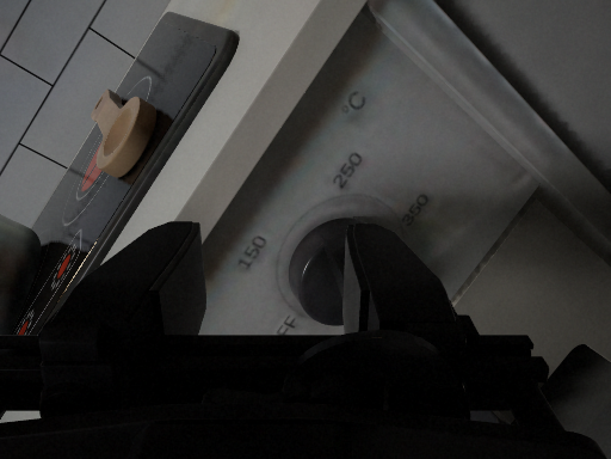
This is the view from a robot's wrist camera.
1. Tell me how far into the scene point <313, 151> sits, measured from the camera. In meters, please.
Roughly 0.170 m
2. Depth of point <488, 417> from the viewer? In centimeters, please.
Roughly 23.1 cm
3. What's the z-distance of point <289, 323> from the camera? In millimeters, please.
Roughly 196 mm
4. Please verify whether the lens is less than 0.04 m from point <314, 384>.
No
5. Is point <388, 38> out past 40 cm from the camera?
No
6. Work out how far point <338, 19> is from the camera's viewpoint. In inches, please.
Roughly 5.8 in
